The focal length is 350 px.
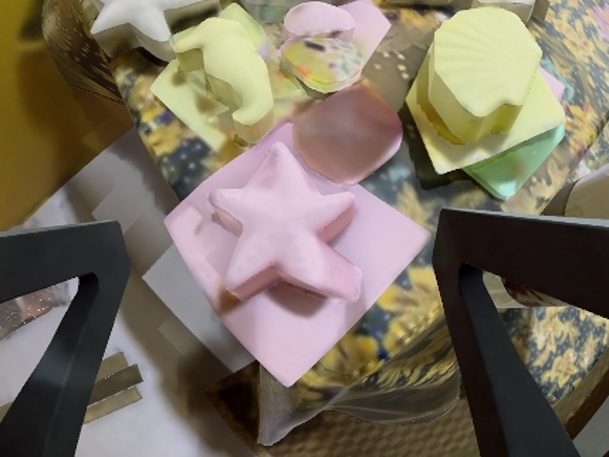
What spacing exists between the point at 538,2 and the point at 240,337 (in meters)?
0.26

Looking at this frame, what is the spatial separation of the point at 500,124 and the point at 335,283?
0.309 ft

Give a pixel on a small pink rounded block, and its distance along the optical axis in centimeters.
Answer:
(313, 36), 14.5 centimeters

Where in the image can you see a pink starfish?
(310, 229)

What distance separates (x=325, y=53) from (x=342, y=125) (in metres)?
0.03

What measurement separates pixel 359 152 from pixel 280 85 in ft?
0.16

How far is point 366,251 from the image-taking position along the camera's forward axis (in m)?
0.14

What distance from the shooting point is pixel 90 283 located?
66 millimetres

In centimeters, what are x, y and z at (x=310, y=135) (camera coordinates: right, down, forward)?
(0.2, -4.0, 15.0)

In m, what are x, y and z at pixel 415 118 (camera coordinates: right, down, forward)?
(0.047, -0.046, 0.139)

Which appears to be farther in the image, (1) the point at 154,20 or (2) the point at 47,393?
(1) the point at 154,20

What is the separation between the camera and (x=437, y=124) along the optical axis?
0.450 feet

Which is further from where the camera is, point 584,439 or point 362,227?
point 584,439

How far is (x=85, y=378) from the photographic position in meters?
0.06

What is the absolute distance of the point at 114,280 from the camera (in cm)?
7.3

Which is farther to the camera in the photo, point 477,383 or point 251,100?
point 251,100

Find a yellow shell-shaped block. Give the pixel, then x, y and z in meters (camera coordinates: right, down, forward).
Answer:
(489, 65), at (0.073, -0.062, 0.115)

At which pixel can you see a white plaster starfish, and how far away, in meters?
[158,10], 0.142 meters

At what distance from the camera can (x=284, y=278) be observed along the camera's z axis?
135 mm

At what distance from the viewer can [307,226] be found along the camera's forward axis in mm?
123

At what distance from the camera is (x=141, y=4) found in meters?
0.14
